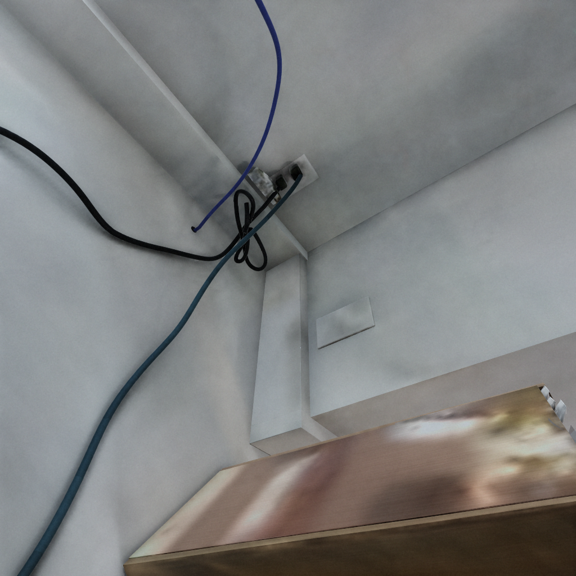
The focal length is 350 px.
farther one between the dark blue cable at [56, 520] and the spot at [332, 99]: the spot at [332, 99]
the spot at [444, 73] camera distance: 61cm
more remote of the spot at [470, 67] and the spot at [453, 324]: the spot at [470, 67]
camera range to the spot at [461, 468]: 25cm
depth of the spot at [199, 140]: 66cm
Distance (the spot at [444, 73], the dark blue cable at [56, 520]): 80cm
